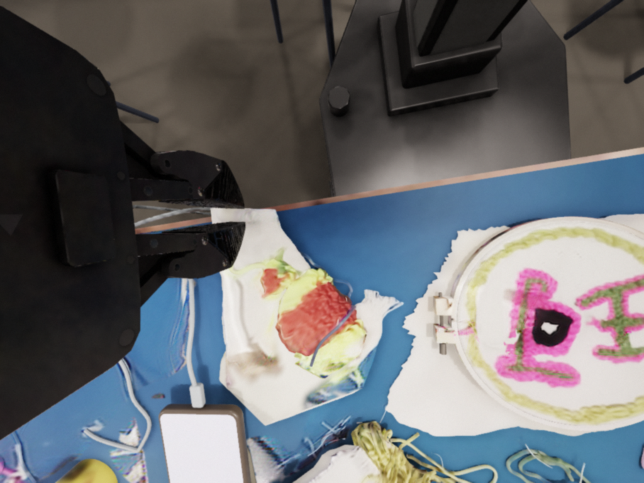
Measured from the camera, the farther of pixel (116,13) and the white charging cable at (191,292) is pixel (116,13).
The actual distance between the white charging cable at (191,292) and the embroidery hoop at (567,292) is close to 29.1 cm.
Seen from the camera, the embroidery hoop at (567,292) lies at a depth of 17.3 cm.
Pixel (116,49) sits 94.8 cm from the camera.
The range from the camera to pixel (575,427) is 17.5 cm.
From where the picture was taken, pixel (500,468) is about 21.7 cm away.
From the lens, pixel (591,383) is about 17.1 cm away.
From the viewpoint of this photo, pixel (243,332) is 22.1 cm away.
